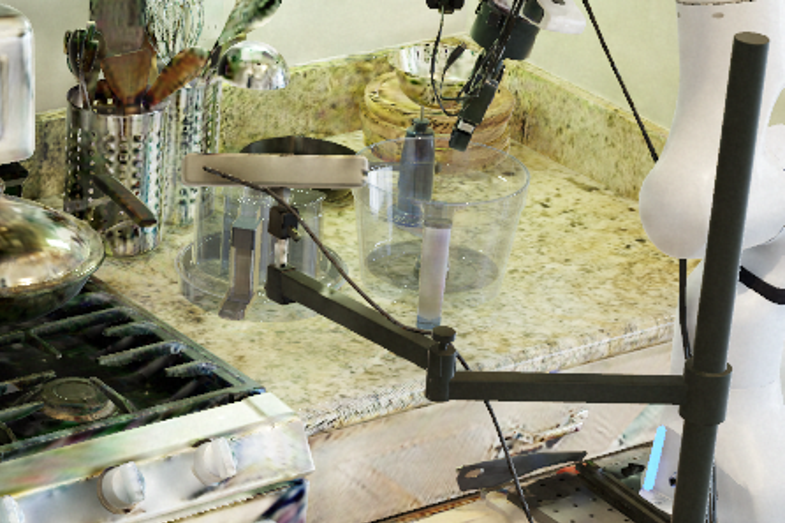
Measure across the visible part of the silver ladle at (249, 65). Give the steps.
Physical size ≈ 8.0 cm
Endpoints: (218, 65), (286, 65)
Apparent size = 286 − 218 = 68 px
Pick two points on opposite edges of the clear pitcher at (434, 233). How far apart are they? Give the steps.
Physical size ≈ 18.1 cm
Endpoints: (357, 233), (515, 233)
Apparent size = 515 − 357 = 158 px
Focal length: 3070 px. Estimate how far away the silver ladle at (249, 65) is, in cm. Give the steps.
Depth = focal length × physical size ÷ apparent size = 3070 × 8.0 ÷ 68 = 361.2 cm
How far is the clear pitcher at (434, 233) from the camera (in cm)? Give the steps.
Depth = focal length × physical size ÷ apparent size = 3070 × 18.1 ÷ 158 = 351.7 cm
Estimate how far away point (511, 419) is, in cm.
347.4
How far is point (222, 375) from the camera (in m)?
3.28
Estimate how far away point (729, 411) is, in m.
3.08
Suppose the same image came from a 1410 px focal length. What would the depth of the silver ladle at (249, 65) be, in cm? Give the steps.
Depth = focal length × physical size ÷ apparent size = 1410 × 8.0 ÷ 68 = 165.9 cm
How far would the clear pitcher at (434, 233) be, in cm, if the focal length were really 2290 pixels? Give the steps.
Depth = focal length × physical size ÷ apparent size = 2290 × 18.1 ÷ 158 = 262.3 cm
